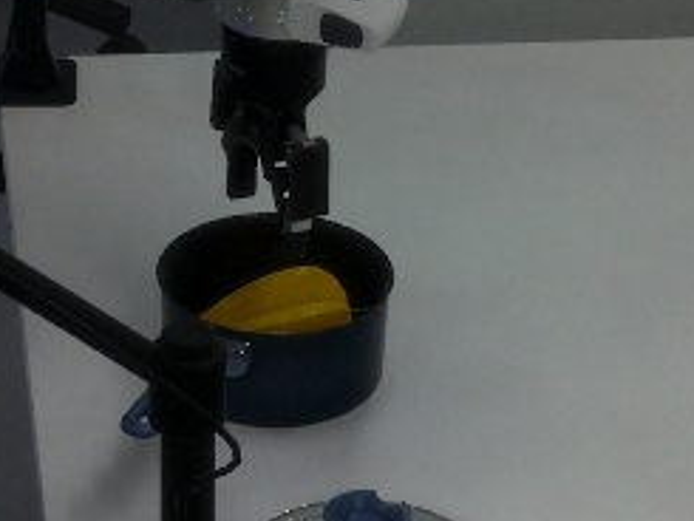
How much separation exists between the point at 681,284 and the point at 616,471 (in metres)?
0.27

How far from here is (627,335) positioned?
12.260 ft

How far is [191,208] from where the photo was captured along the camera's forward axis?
3.88 m

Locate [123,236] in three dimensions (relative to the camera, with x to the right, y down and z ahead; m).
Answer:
(-0.171, -0.018, 3.838)

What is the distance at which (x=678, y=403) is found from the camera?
365.8cm

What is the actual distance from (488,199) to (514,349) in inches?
8.66

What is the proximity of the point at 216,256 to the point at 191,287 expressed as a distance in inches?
1.19

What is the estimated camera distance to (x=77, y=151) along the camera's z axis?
12.953 ft

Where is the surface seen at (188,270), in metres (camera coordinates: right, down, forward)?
(-0.116, 0.007, 3.688)

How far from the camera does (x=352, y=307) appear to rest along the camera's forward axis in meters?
3.71

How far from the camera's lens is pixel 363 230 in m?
3.86

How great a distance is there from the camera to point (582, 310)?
376.6 cm

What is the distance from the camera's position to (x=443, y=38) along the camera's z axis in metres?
4.69

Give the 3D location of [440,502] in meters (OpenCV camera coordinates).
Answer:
(0.066, 0.170, 3.537)

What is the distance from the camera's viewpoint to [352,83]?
13.309ft
